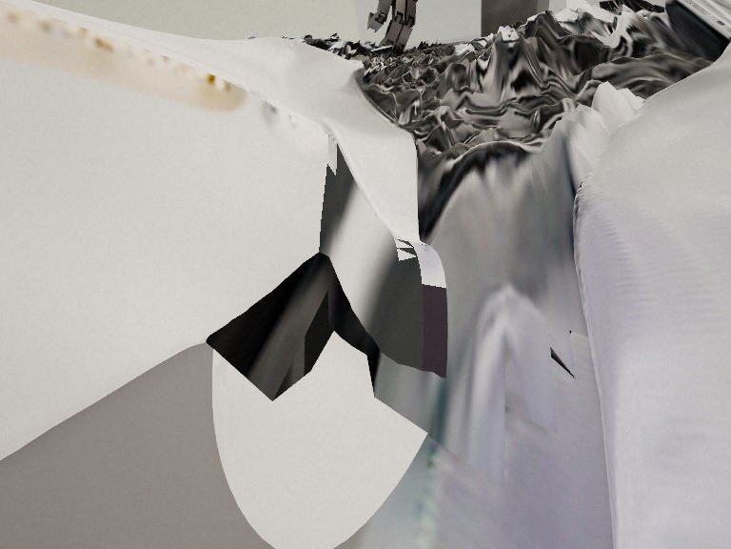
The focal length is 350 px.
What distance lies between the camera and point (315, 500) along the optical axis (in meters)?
0.09

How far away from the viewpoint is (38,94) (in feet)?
0.32

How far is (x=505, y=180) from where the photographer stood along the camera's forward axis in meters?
0.18

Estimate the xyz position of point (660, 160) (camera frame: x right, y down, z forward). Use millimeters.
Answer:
(124, -48, 146)

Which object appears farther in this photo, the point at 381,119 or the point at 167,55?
the point at 381,119

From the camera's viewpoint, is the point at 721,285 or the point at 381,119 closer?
the point at 721,285

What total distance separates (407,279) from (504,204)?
0.09 metres

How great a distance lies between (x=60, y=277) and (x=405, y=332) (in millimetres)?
110

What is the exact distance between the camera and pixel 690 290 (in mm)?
92

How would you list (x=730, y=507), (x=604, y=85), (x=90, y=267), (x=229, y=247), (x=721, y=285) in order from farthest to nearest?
1. (x=604, y=85)
2. (x=229, y=247)
3. (x=90, y=267)
4. (x=721, y=285)
5. (x=730, y=507)

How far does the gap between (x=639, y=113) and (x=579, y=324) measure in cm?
15.5

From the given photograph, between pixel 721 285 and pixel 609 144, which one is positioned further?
pixel 609 144

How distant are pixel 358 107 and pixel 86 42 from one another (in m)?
0.15

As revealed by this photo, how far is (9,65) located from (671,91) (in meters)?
0.30

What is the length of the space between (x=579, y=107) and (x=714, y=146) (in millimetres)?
87

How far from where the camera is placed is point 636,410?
0.07 m

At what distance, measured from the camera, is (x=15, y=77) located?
0.09 metres

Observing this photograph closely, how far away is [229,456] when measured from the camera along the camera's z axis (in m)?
0.10

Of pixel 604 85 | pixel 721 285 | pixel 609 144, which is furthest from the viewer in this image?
pixel 604 85

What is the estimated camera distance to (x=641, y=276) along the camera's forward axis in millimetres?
102

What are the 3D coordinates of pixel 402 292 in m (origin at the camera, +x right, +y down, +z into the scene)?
(0.012, 0.006, 0.112)

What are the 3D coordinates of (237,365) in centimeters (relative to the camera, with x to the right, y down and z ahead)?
(-4.9, 3.5, 13.2)

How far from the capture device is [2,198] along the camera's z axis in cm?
9.6
